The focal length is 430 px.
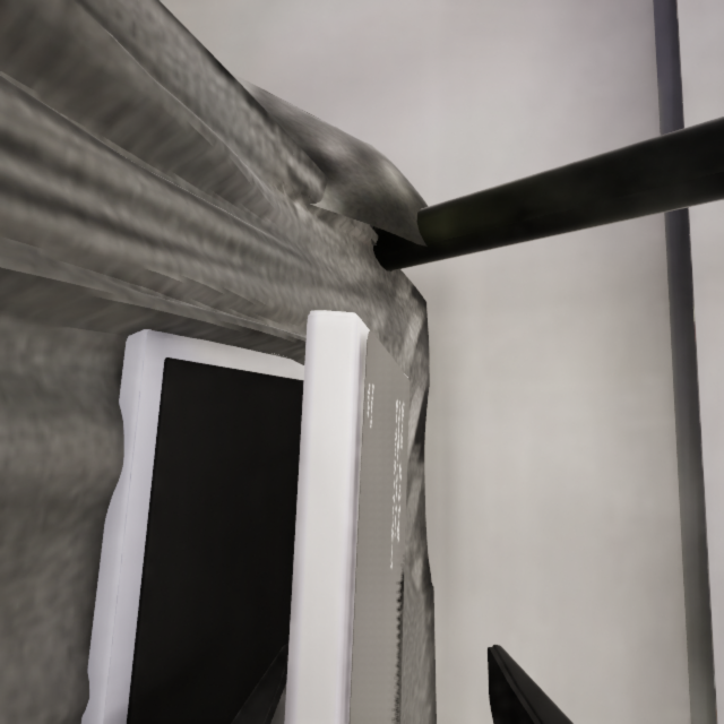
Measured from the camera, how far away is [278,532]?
127 mm

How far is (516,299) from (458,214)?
0.08 meters

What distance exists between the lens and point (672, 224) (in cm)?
20.5

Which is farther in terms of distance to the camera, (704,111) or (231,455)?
(704,111)

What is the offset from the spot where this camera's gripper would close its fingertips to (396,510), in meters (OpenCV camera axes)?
(0.004, -0.021, 0.040)

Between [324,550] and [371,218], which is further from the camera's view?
[371,218]

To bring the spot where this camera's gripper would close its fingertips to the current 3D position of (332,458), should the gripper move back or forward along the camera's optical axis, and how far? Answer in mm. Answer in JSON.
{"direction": "back", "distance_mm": 19}

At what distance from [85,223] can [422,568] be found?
9.54 inches

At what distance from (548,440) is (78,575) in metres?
0.21

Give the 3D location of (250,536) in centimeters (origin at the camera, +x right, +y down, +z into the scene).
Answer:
(-3.1, 4.8, 11.7)

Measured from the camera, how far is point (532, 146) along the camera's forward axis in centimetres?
24.0

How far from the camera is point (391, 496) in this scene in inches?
4.75

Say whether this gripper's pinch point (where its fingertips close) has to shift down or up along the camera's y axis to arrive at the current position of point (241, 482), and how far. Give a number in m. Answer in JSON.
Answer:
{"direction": "up", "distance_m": 0.035}

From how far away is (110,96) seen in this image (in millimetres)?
91

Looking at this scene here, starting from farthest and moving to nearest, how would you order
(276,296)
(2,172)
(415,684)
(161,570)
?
(415,684)
(276,296)
(161,570)
(2,172)

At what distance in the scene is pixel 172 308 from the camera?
0.09m

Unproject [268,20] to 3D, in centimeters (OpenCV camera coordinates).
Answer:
(-7.6, -27.9, 35.1)

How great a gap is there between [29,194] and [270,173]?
0.287 ft

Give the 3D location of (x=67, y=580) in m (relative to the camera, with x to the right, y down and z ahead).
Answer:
(-0.060, 0.045, 0.087)

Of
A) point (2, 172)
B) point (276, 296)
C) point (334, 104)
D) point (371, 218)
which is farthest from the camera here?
point (334, 104)

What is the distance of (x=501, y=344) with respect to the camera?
244mm

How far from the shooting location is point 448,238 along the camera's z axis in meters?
0.19

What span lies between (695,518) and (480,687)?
148 millimetres

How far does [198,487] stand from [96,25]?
97mm

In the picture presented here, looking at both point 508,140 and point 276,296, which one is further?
point 508,140

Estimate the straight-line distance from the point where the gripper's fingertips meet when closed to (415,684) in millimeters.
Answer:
175

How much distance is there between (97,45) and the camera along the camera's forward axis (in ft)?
0.27
